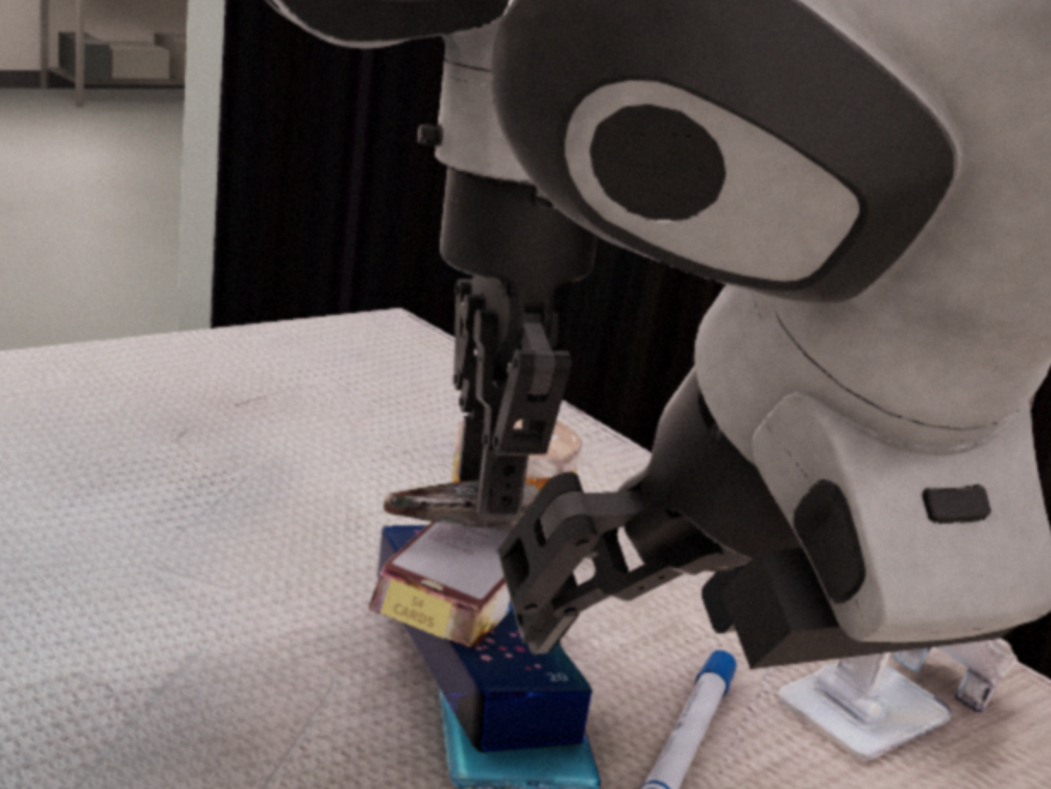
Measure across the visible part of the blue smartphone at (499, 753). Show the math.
Actual span: about 7.5 cm
Endpoints: (445, 738), (600, 782)
Apparent span = sqrt((600 - 445)^2 + (782 - 738)^2) = 161 px
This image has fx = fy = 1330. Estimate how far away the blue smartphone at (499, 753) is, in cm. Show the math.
Distance = focal length * actual span / apparent span = 1330 * 7.5 / 161 = 62.0 cm
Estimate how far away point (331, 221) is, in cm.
128.7
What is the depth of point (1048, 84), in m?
0.282
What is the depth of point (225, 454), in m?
0.923
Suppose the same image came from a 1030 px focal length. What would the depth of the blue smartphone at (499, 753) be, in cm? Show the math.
Distance = focal length * actual span / apparent span = 1030 * 7.5 / 161 = 48.0 cm
